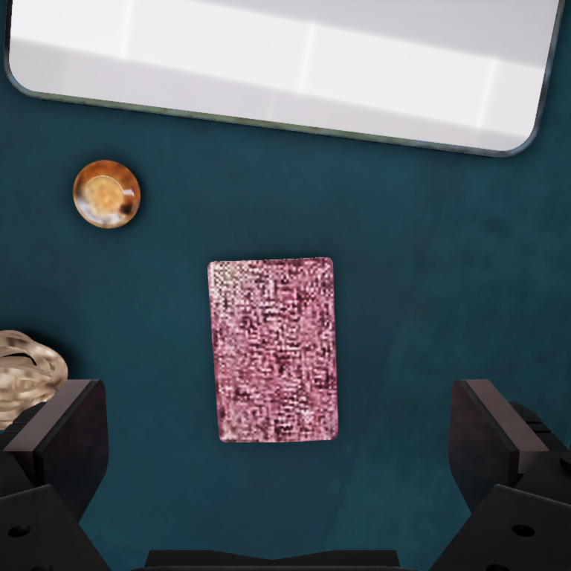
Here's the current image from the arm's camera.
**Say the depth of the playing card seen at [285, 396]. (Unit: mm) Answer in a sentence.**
From where the picture was taken, the playing card seen at [285, 396] is about 311 mm away.

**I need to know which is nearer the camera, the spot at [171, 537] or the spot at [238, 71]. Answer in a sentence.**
In the comparison between the spot at [171, 537] and the spot at [238, 71], the closer to the camera is the spot at [238, 71].

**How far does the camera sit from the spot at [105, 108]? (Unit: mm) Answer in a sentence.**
From where the picture was taken, the spot at [105, 108] is about 292 mm away.

